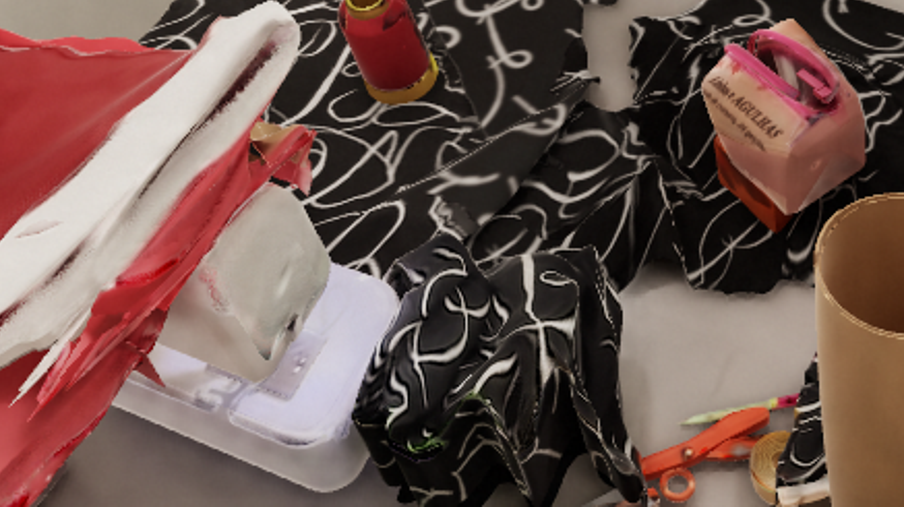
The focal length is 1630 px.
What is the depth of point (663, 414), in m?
1.079
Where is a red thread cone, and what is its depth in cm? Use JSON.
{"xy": [385, 30], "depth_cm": 123.6}
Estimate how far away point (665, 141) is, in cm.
121.1
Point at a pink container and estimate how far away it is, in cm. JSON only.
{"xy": [778, 112], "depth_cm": 105.4}
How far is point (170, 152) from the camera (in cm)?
86.6
